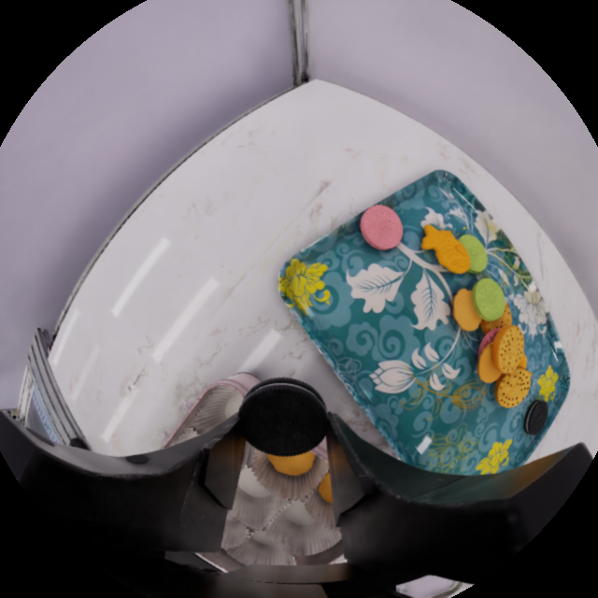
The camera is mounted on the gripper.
(1) How far away is the pink cookie at 382,224 from the hand's fingertips? Tell me briefly.
Solution: approx 7.2 inches
(2) Which way is the bright orange fish cookie at 454,262 from the hand, and how far along each of the hand's axes? Tell me briefly.
Solution: 6.4 inches to the right, 1.7 inches up and 4.6 inches forward.
(3) how far in front of the tool tip is the orange cookie at 513,337, along the approach
Tell me briefly.
Solution: 1.8 inches from the fingertips.
(4) So is the orange cookie at 513,337 left of the fingers, or right of them? Tell me briefly.
Solution: Confirmed: right.
